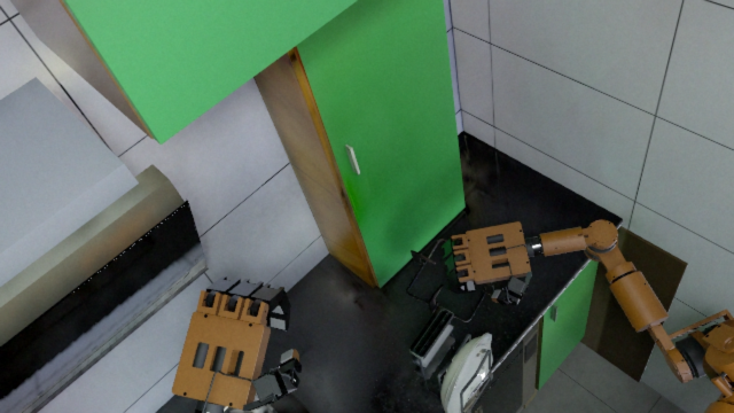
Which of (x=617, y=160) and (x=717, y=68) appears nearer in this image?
(x=717, y=68)

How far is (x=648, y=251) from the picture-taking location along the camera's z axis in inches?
64.37

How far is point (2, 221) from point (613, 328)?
6.070 feet

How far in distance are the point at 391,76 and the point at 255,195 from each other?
1.419ft

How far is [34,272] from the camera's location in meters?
0.757

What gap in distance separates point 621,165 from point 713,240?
0.884 ft

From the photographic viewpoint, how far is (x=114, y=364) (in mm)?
1370

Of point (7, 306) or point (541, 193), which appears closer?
point (7, 306)

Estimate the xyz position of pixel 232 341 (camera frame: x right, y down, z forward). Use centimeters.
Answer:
(-20.1, 20.1, 91.6)

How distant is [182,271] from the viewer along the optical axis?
3.852ft

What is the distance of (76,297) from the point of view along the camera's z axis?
0.819 meters

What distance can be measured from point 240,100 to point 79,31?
0.642 metres

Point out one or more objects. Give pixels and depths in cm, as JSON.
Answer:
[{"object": "dark grey rack", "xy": [437, 334], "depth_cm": 130.0}, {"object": "pale plate", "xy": [447, 375], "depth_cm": 129.3}]

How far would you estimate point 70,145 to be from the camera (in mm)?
830

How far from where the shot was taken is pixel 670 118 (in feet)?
4.254

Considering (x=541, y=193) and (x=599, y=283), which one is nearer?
(x=541, y=193)

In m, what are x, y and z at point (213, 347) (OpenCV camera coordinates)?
(-0.229, 0.210, 0.917)

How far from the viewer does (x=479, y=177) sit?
1.816m
